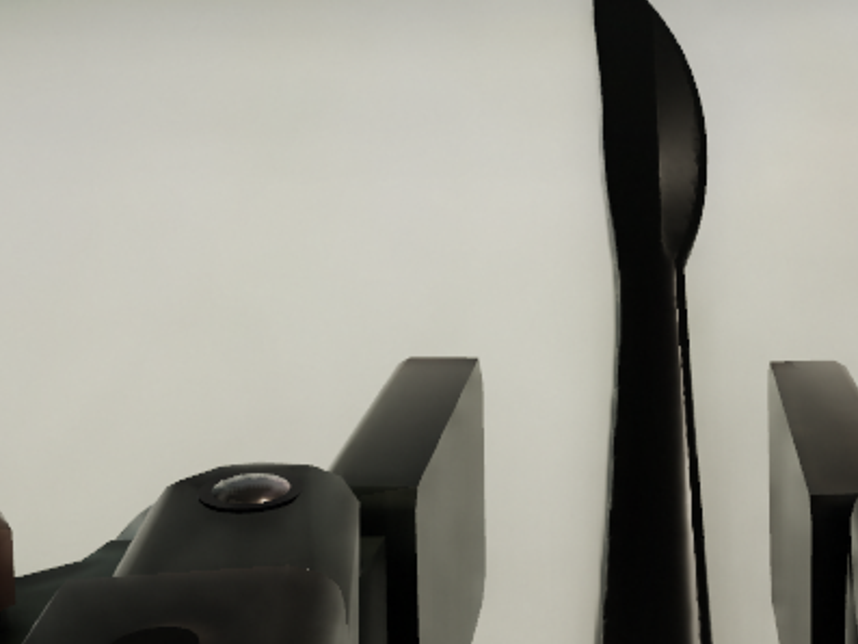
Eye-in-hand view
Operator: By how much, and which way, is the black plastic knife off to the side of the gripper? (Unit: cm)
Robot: right 0.7 centimetres
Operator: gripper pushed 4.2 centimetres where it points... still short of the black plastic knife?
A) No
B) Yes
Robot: B) Yes
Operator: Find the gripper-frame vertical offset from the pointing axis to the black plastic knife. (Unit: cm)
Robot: up 0.7 centimetres
